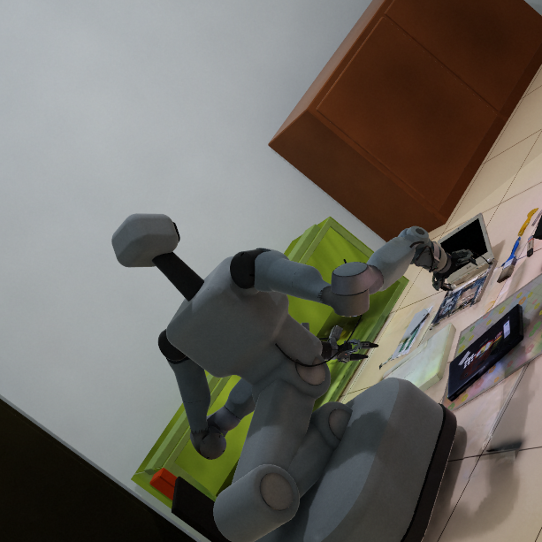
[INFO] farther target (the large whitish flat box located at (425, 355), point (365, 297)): the large whitish flat box located at (425, 355)
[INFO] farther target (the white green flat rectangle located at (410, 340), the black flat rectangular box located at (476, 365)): the white green flat rectangle
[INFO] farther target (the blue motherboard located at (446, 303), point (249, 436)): the blue motherboard located at (446, 303)
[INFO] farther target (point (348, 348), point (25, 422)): point (25, 422)
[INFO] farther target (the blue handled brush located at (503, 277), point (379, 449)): the blue handled brush located at (503, 277)
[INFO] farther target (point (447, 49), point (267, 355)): point (447, 49)
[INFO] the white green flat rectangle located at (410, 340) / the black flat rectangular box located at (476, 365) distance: 0.69 metres
